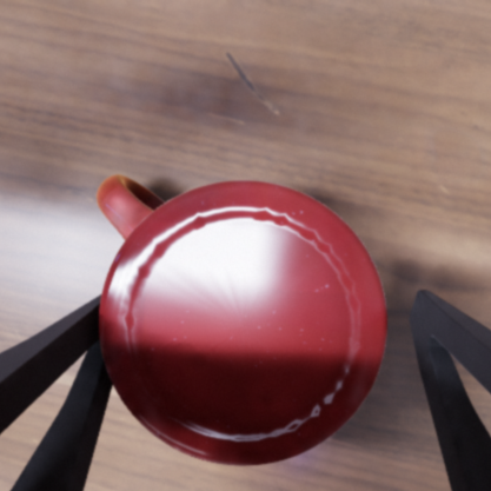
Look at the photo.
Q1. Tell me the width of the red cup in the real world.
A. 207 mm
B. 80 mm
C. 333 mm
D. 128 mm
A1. B. 80 mm

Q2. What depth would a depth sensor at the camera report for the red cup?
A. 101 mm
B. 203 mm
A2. A. 101 mm

